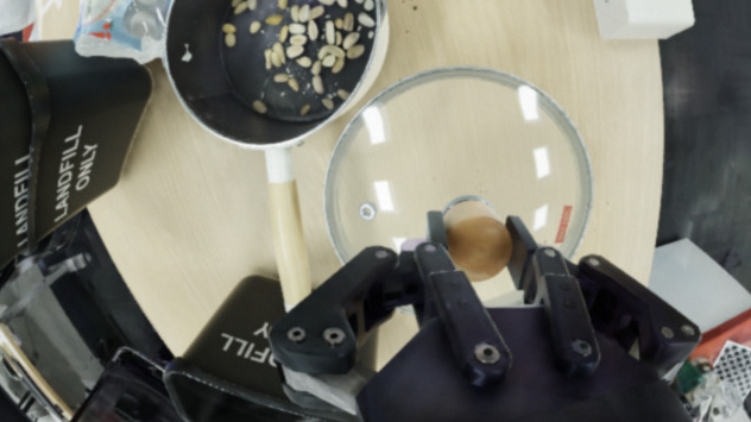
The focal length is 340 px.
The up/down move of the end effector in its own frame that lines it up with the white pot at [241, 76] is 3.3 inches up.
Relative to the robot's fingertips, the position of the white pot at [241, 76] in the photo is higher.
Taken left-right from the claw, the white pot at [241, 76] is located 7.4 inches to the left.
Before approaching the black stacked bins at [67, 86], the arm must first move 11.3 inches to the left and 4.1 inches up.
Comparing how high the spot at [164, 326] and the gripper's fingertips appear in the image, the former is lower.
